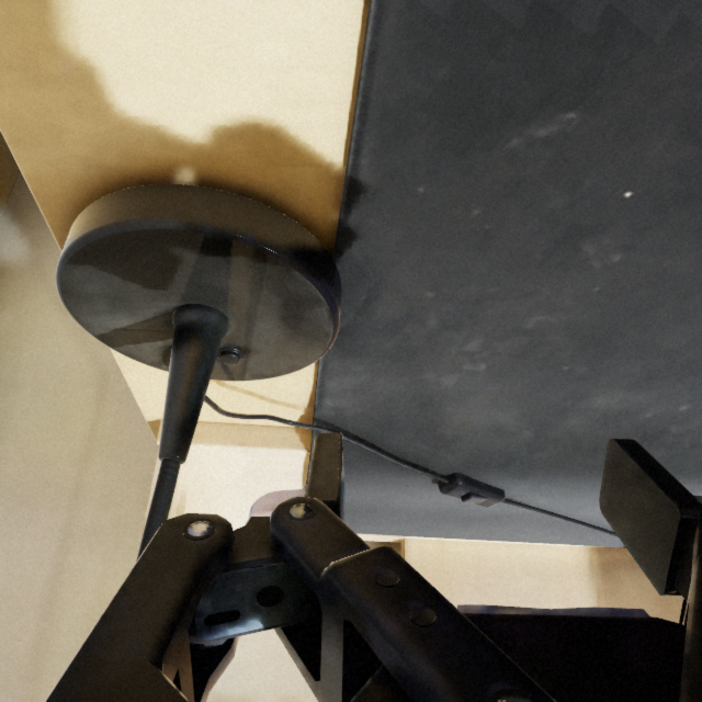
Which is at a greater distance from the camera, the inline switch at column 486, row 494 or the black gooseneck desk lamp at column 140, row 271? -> the inline switch
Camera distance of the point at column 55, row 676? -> 57.7 cm
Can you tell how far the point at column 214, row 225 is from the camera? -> 21.4 cm
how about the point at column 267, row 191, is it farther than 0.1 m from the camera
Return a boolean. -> true
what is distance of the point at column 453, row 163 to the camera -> 20.9 cm
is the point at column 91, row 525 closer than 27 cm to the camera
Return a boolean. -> false
